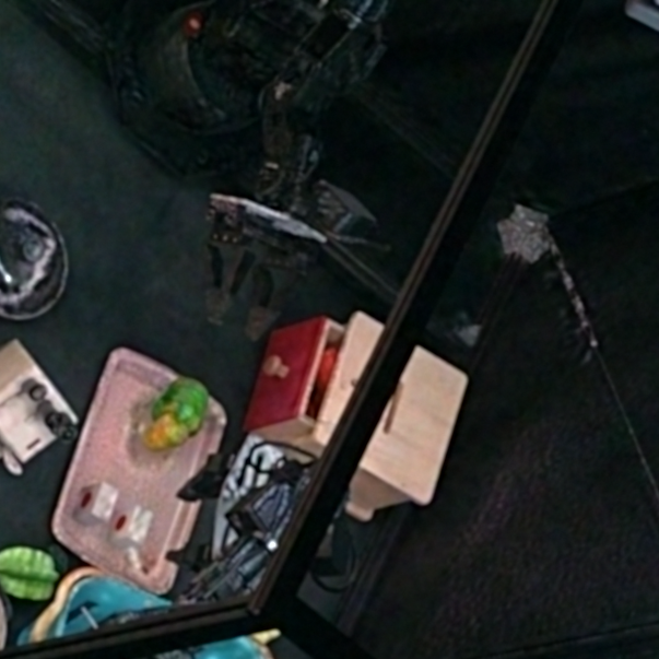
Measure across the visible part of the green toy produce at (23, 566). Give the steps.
Physical span ≈ 4.7 cm
Edges: (14, 594), (29, 549)
Span in pixels = sqrt((29 - 14)^2 + (594 - 549)^2) = 47 px
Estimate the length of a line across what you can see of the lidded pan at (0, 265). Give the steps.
Physical span ≈ 11.8 cm
Edges: (14, 195), (14, 315)
Span in pixels = 315 - 195 = 120 px
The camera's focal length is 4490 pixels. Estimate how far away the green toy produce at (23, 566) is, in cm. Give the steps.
Depth = focal length * physical span / span in pixels = 4490 * 4.7 / 47 = 449.0 cm
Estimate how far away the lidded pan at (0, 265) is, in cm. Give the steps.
Depth = focal length * physical span / span in pixels = 4490 * 11.8 / 120 = 441.5 cm
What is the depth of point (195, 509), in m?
4.450
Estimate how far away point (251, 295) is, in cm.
455.4
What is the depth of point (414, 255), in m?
4.690
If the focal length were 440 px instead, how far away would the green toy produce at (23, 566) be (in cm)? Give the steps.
Depth = focal length * physical span / span in pixels = 440 * 4.7 / 47 = 44.0 cm
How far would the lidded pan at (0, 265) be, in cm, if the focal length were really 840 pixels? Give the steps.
Depth = focal length * physical span / span in pixels = 840 * 11.8 / 120 = 82.6 cm
